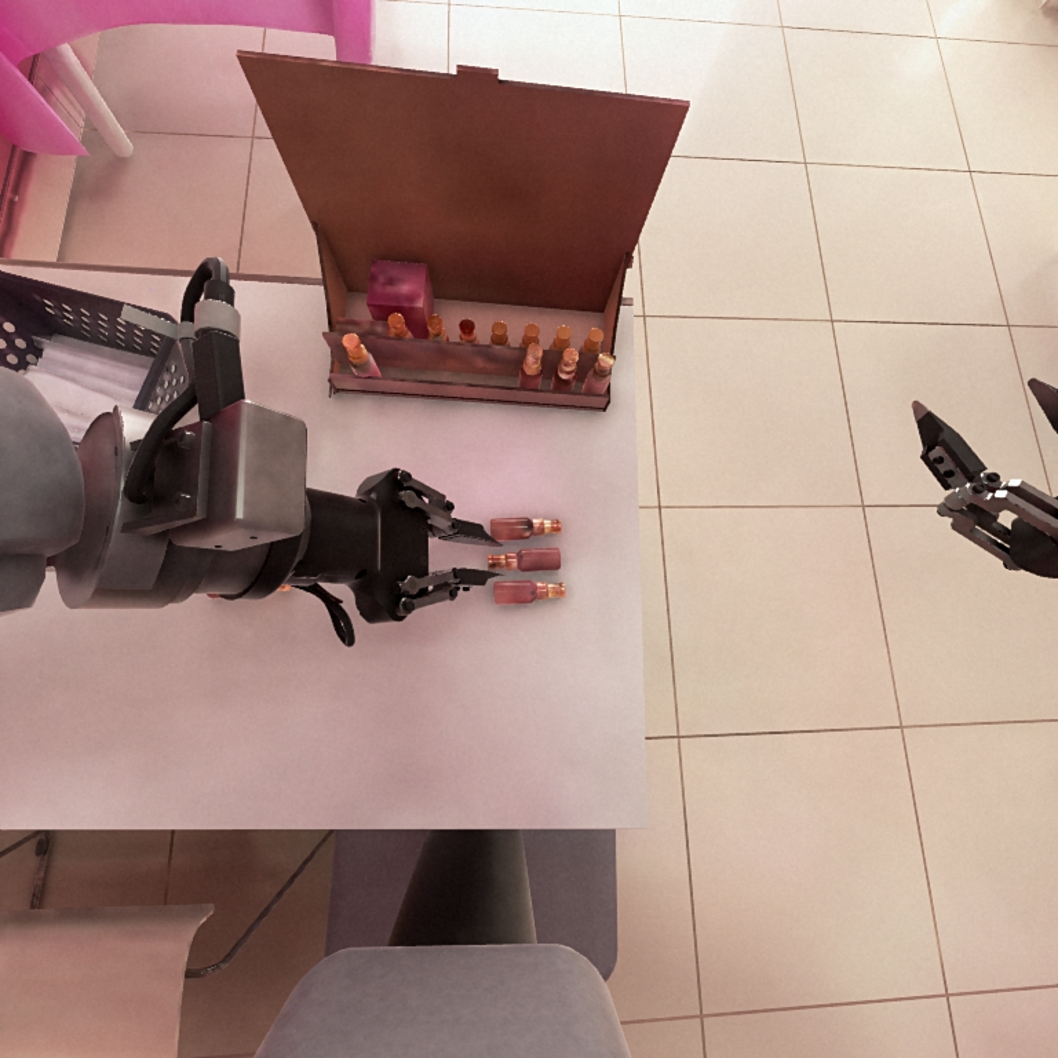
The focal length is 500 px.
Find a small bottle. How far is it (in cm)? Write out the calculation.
Position in the image: (536, 564)
Edges: (487, 562), (560, 558)
Apparent span = sqrt((560 - 487)**2 + (562 - 558)**2) = 73 px
Physical span ~ 5.8 cm
Distance from the camera = focal length * physical span / apparent span = 500 * 5.8 / 73 = 39.7 cm
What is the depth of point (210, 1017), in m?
0.963
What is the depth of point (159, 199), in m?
1.330
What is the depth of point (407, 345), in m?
0.395
